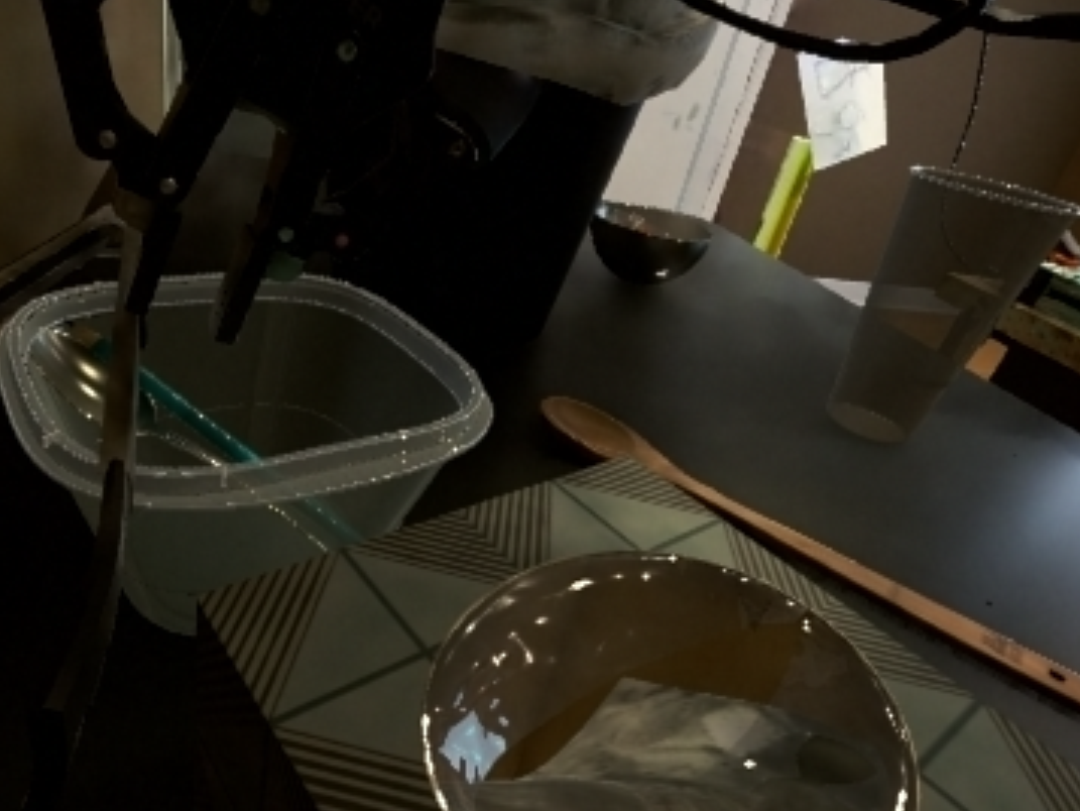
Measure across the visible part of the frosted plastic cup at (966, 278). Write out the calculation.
Real span ≈ 17.9 cm
Edge pixels: (909, 438), (1001, 182)
Span in pixels = √((1001 - 909)² + (438 - 182)²) = 272 px
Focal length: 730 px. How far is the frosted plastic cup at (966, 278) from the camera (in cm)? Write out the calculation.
Depth = focal length × real span / span in pixels = 730 × 17.9 / 272 = 48.0 cm
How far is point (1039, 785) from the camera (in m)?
0.116
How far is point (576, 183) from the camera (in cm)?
47.6
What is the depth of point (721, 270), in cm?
85.2
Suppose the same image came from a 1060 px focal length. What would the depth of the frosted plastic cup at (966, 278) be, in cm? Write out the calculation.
Depth = focal length × real span / span in pixels = 1060 × 17.9 / 272 = 69.8 cm
